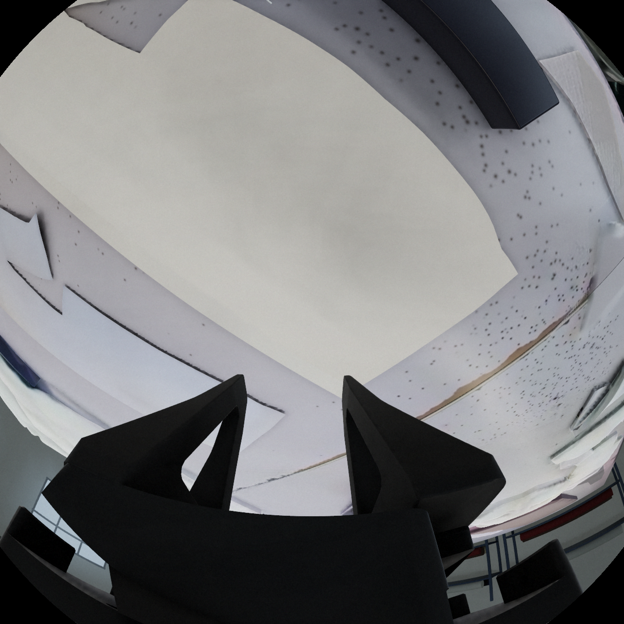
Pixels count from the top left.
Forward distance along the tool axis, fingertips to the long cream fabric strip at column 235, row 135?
43 mm
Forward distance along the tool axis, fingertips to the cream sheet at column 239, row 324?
70 mm
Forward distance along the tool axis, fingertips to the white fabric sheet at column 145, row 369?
96 mm
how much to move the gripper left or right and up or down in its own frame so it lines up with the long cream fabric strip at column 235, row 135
left by 30 mm and up by 112 mm
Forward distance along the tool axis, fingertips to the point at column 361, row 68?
32 mm
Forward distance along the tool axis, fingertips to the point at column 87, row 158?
51 mm
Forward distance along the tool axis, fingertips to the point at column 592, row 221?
28 mm
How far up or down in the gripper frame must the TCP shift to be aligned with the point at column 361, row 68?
up by 145 mm
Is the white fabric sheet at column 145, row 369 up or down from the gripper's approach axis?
down
